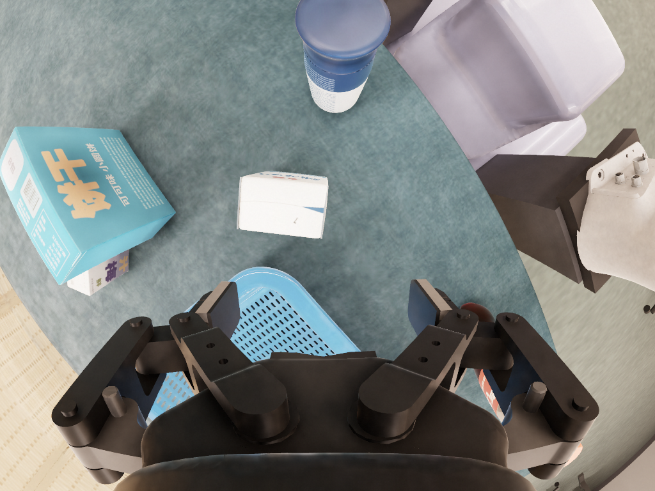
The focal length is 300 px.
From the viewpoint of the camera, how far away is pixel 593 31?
0.220 metres

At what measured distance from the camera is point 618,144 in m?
0.272

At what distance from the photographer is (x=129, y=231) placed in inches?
9.11

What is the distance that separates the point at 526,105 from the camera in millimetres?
330

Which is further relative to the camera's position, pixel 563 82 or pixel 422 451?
pixel 563 82

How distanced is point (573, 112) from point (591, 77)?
0.066 m

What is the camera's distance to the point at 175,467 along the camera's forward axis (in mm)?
23

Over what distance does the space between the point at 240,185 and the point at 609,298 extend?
1.946 metres

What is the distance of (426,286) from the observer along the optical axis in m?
0.131

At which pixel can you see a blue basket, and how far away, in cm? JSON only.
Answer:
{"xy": [251, 284], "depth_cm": 23.2}

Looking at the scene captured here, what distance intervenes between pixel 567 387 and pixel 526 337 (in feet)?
0.089

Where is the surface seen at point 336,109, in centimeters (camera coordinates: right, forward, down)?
(0.9, 27.0, -13.1)

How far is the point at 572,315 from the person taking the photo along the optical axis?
3.877 ft

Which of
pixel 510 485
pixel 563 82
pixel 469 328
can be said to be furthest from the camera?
pixel 563 82

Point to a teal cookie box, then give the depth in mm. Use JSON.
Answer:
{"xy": [71, 189], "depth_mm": 182}

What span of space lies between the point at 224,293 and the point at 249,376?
71mm

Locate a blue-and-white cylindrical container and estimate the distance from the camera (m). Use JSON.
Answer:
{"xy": [342, 98], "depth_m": 0.220}

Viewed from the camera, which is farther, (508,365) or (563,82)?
(563,82)

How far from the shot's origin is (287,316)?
352 mm

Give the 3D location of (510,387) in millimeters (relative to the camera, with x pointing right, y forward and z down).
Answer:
(59, 77, 45)

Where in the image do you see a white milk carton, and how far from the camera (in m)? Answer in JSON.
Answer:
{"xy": [286, 212], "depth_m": 0.218}
